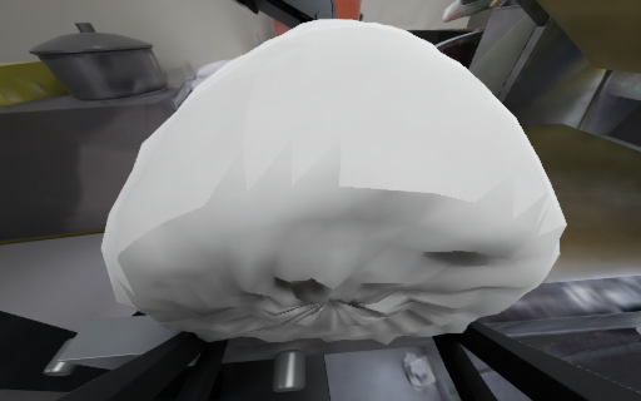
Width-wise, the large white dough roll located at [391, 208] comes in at 84 millimetres.
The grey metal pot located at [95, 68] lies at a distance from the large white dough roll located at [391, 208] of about 1256 millimetres.
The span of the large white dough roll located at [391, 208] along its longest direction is 122 millimetres.
